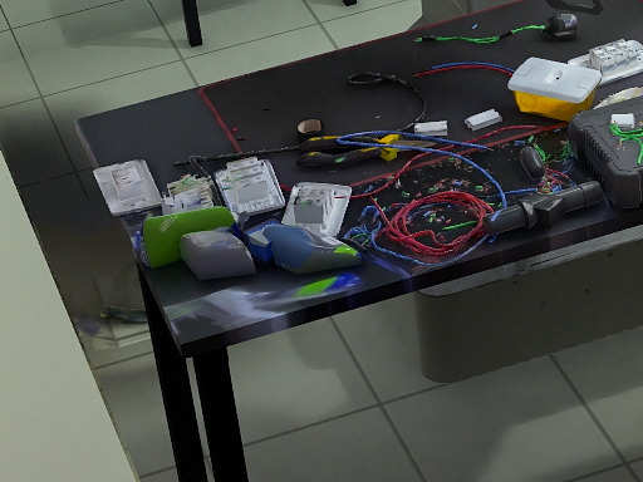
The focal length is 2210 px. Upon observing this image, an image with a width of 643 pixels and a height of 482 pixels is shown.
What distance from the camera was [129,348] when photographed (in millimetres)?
4017

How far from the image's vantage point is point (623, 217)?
2961mm

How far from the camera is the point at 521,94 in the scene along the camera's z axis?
10.347 feet

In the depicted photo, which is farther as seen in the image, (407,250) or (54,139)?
(54,139)

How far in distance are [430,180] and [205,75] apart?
1.74 m

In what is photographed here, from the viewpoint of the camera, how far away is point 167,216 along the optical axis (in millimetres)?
2947

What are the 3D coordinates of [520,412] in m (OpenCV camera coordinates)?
(0.338, 0.291, 3.764)

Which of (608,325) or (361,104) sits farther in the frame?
(608,325)

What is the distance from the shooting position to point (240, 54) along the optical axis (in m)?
4.80

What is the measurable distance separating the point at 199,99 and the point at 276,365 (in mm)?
772

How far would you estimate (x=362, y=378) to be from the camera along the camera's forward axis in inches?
152.76

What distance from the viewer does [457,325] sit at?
368.2 cm

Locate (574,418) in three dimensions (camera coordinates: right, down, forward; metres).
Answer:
(0.427, 0.300, 3.737)

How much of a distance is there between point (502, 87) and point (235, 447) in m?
0.68

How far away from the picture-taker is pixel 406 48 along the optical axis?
10.996 feet

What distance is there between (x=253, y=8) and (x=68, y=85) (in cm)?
47.2

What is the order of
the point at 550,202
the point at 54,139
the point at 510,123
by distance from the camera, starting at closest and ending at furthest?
the point at 550,202 < the point at 510,123 < the point at 54,139
